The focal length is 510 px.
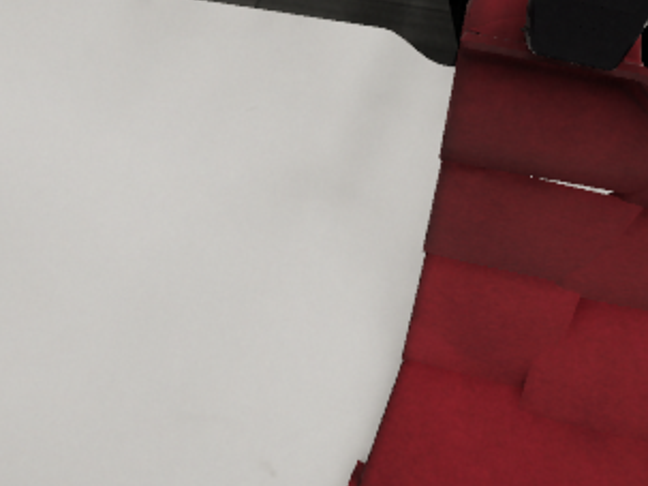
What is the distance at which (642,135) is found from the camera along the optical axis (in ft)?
0.42

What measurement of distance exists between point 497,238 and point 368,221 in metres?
0.13

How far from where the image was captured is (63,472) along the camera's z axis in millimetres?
379

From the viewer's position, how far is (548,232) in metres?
0.21

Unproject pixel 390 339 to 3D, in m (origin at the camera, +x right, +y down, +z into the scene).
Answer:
(0.045, 0.054, 0.325)

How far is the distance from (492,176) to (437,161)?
15.7 cm

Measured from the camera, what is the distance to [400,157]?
35.2 cm

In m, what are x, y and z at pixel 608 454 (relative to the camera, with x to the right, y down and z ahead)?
(0.149, 0.108, 0.263)

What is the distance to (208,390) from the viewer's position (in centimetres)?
35.9

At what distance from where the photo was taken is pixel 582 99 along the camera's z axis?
126mm

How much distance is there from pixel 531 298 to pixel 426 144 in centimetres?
14.0

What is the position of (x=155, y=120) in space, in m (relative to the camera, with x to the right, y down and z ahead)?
(-0.122, -0.100, 0.433)

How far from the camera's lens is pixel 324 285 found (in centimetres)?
34.9

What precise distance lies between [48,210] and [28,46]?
0.559 feet

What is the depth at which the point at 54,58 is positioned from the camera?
489 mm

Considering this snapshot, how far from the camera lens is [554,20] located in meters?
0.10
